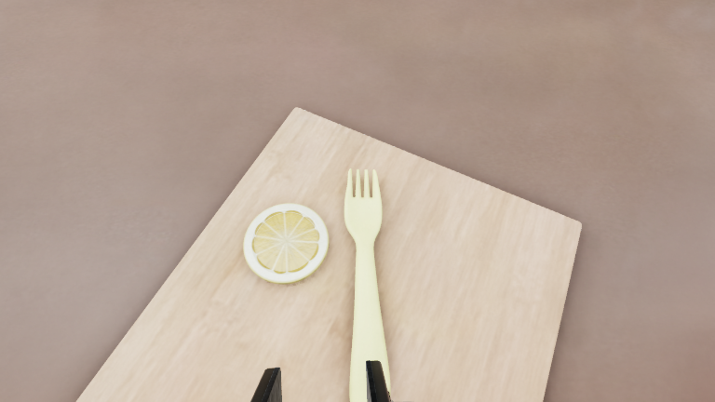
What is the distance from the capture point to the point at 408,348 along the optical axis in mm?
218

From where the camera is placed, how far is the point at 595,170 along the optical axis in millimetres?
297

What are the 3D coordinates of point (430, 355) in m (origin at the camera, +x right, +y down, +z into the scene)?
(0.044, 0.093, 0.217)

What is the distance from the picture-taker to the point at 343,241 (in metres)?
0.248

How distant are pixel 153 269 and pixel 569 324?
0.947 feet

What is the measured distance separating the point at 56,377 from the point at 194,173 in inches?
6.19

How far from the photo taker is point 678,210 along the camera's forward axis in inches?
11.07

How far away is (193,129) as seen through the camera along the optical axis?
309 mm

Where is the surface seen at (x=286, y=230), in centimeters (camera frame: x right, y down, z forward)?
(-4.9, 2.0, 24.7)

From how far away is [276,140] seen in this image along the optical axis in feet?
0.939

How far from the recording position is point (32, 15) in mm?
372

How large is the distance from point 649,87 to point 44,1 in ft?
2.033

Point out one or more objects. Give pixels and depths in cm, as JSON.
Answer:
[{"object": "pale yellow fork", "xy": [373, 345], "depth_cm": 21.0}]

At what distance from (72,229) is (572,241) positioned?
0.362m

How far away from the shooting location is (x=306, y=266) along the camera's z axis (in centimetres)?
23.5

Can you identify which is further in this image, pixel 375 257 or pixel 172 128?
pixel 172 128

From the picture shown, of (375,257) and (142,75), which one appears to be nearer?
(375,257)

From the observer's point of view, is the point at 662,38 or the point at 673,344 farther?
the point at 662,38
